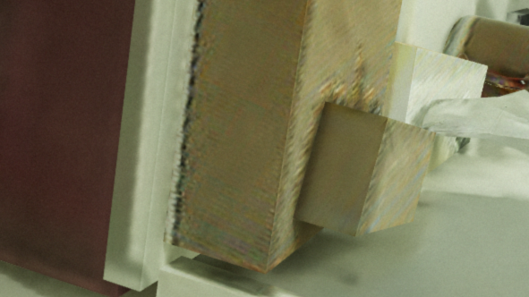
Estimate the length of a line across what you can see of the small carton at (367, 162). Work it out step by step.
Actual span ≈ 8.1 cm
Opposite edges: (348, 234), (381, 116)
Apparent span = √((381 − 348)² + (234 − 116)²) = 123 px
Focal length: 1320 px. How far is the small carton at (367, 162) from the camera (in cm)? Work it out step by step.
Distance from the camera = focal length × actual span ÷ apparent span = 1320 × 8.1 ÷ 123 = 86.9 cm
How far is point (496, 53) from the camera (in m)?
1.40
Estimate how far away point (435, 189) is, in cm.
115.6
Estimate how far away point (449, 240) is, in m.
1.04
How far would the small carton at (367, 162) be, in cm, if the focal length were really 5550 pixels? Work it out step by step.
Distance from the camera = focal length × actual span ÷ apparent span = 5550 × 8.1 ÷ 123 = 365.5 cm
